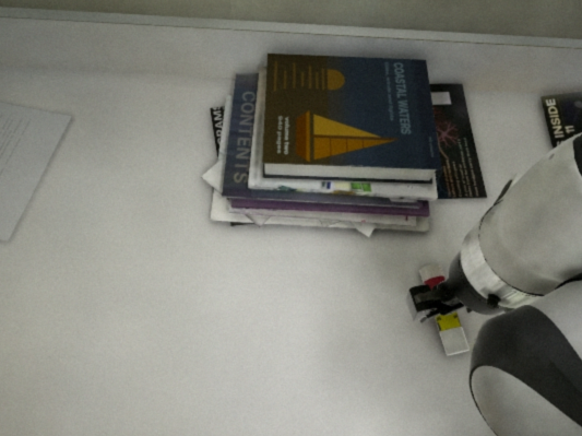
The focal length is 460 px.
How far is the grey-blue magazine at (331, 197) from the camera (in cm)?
64.3
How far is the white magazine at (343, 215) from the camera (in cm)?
64.9
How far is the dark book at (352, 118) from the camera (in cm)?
64.1
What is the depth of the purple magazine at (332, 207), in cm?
64.4
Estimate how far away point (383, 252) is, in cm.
64.4
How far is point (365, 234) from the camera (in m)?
0.639
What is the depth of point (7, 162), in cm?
67.1
